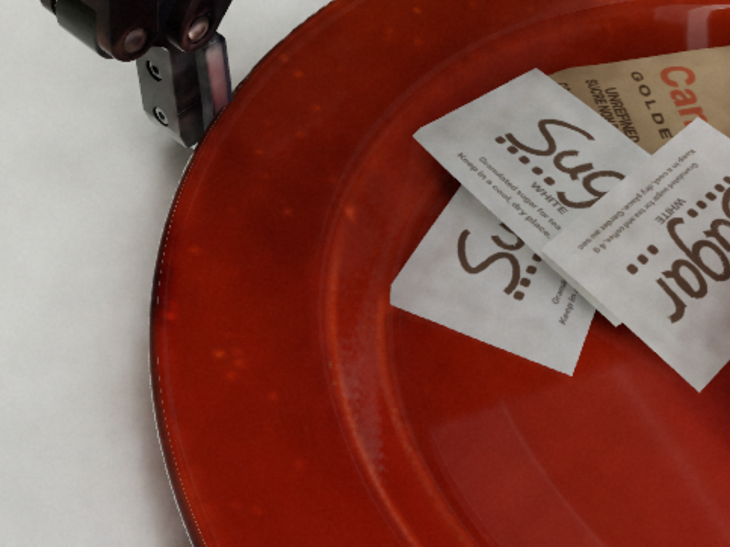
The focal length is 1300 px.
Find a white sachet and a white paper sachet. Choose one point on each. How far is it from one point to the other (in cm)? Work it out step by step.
White sachet: pixel (463, 262), depth ≈ 28.1 cm
White paper sachet: pixel (685, 245), depth ≈ 27.8 cm
Difference in the image plane ≈ 4.7 cm
Depth difference = 28.1 − 27.8 = 0.3 cm
Total distance = √(difference in the image plane² + depth difference²) = √(4.7² + 0.3²) = 4.7 cm
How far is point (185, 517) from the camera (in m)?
0.221
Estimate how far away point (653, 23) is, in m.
0.324
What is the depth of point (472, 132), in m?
0.302
